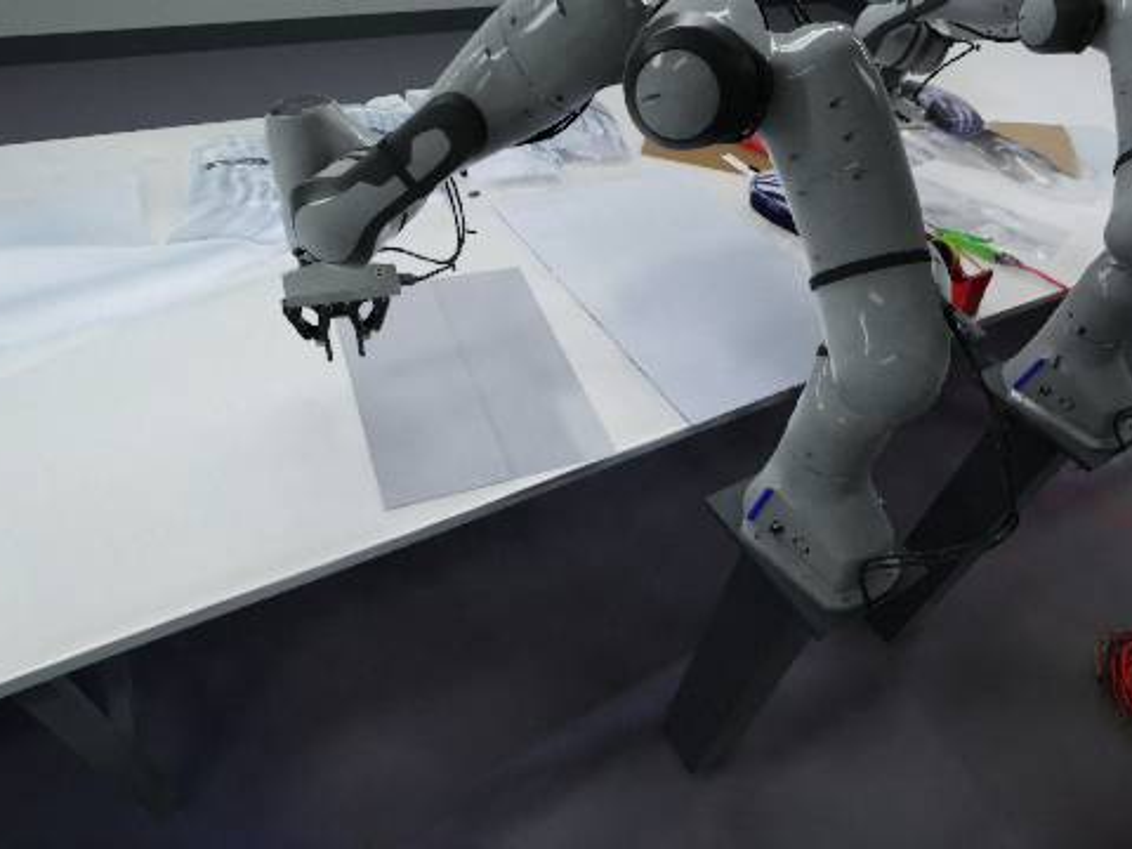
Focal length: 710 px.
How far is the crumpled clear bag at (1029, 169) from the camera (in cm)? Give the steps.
True span ≈ 37.4 cm
Edges: (960, 134), (1091, 200)
Span in pixels = √((1091 − 960)² + (200 − 134)²) = 147 px
Distance from the camera = focal length × true span ÷ span in pixels = 710 × 37.4 ÷ 147 = 180.6 cm
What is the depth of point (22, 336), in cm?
104.5
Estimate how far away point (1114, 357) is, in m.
1.128
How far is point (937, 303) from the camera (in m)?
0.662
